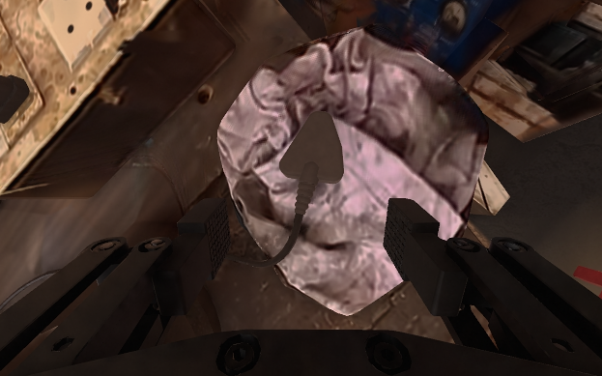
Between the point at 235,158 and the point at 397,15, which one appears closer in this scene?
the point at 235,158

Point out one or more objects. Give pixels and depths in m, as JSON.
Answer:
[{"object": "plug", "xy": [306, 152], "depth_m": 0.128}]

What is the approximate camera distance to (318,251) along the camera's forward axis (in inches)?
5.99

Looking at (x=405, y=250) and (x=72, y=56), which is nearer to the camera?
(x=405, y=250)

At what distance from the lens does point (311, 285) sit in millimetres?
152

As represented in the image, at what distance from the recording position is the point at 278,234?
0.161 metres

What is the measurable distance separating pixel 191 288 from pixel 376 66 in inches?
5.51

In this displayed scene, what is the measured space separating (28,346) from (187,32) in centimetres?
20.1

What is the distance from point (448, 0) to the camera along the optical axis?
26.4cm

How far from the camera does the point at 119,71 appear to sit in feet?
0.490

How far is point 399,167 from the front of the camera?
5.23 inches

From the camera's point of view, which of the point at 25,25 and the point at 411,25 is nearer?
the point at 25,25

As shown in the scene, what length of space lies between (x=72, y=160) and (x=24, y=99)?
0.045m

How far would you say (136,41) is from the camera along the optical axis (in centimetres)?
14.2

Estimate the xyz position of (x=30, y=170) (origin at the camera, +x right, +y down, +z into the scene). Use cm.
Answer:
(-18.5, -1.2, 16.7)

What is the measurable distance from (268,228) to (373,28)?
0.140 metres

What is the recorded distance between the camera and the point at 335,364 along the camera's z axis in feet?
0.081

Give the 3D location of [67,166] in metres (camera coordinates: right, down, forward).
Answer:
(-0.174, -0.016, 0.181)
